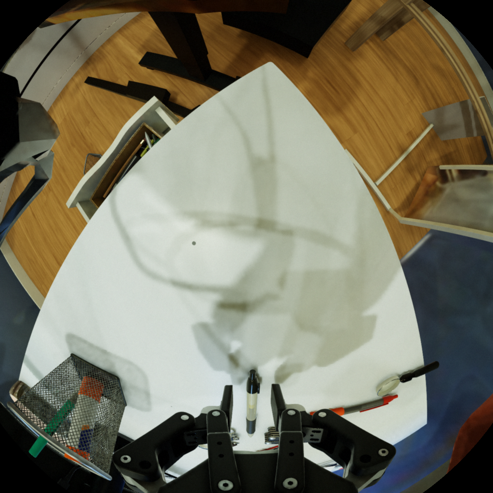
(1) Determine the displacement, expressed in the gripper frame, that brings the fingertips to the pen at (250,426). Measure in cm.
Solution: left 0.0, down 7.2, forward 3.2
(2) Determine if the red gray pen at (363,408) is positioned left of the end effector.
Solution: No
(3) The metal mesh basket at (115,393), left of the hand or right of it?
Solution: left
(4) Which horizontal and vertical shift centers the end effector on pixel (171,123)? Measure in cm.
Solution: left 15.1, up 37.7
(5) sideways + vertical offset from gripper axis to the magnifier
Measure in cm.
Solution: right 15.7, down 3.3
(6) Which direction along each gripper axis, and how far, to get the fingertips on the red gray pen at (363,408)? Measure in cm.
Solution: right 13.0, down 6.6, forward 3.0
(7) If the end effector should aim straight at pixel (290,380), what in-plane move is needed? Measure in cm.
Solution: right 3.4, up 0.3
